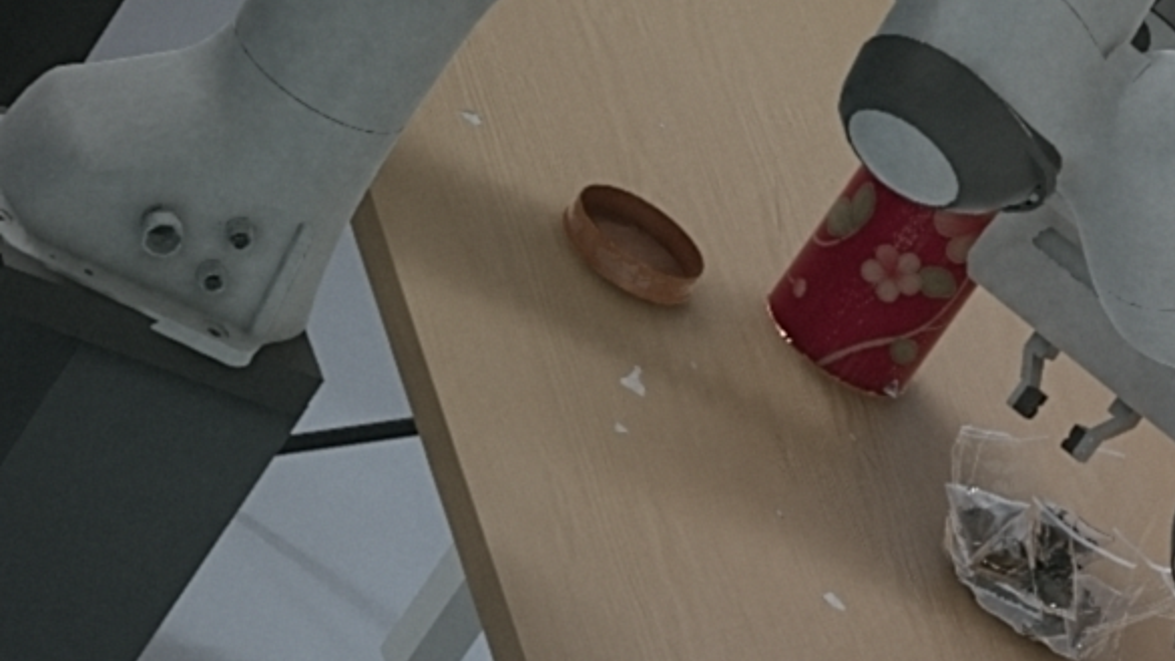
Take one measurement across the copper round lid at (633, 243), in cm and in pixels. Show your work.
Physical size ≈ 8.8 cm
Opposite edges: (572, 202), (694, 284)
Size in the image = √((694 - 572)² + (284 - 202)²) = 147 px
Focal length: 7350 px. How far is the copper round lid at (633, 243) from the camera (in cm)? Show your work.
Depth = focal length · physical size / size in the image = 7350 · 8.8 / 147 = 440.0 cm
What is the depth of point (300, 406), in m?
4.024
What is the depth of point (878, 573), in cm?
429.4
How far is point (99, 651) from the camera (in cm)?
410.9
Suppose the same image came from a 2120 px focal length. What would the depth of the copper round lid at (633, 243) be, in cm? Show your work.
Depth = focal length · physical size / size in the image = 2120 · 8.8 / 147 = 126.9 cm
